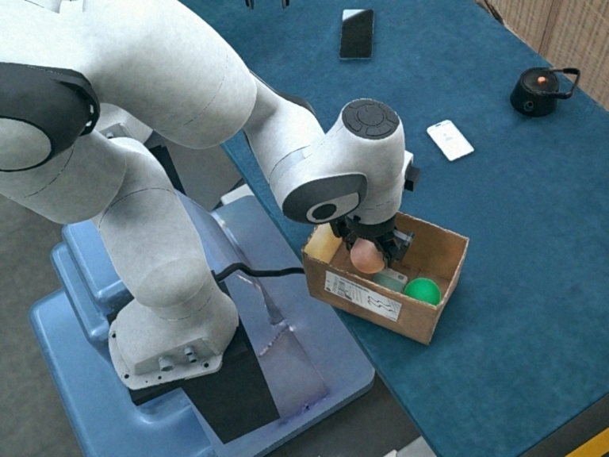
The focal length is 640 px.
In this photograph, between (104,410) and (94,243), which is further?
(104,410)

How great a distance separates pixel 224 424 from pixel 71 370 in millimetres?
470

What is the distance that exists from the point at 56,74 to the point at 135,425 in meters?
1.17

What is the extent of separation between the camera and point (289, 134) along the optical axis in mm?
801

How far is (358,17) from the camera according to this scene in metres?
1.51

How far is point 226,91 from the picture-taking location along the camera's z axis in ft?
1.92

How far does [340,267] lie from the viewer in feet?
3.80

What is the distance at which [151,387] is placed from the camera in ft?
3.44

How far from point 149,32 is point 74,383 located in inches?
49.19

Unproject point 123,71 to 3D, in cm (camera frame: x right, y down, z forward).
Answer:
(-14.7, -12.7, 52.1)

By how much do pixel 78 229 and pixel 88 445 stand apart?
22.15 inches

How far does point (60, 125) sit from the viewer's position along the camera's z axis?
1.614 feet

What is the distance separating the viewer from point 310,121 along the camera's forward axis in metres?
0.82

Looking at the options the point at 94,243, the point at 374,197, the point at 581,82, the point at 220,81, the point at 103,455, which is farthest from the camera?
the point at 581,82

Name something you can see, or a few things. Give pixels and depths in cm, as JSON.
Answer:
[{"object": "black phone", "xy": [358, 37], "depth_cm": 147.1}, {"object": "white card holder", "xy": [453, 149], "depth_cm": 128.5}, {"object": "black kettle", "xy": [530, 103], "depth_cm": 128.6}]

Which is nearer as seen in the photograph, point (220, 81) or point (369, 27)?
point (220, 81)

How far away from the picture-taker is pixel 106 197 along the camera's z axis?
692mm

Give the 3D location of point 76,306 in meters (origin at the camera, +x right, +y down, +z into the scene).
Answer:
(-0.436, 0.149, 1.224)
